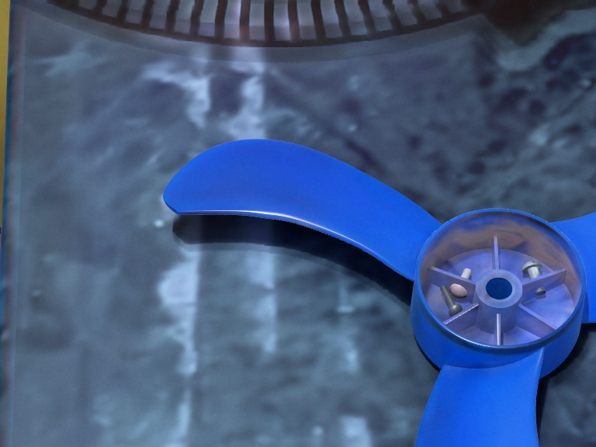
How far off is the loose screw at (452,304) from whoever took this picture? 26.3 inches
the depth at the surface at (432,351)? 25.9 inches
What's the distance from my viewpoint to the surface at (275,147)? 27.3 inches
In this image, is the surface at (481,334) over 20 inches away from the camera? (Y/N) Y
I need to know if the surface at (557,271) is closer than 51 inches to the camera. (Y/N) Y
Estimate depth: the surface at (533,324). 26.1 inches
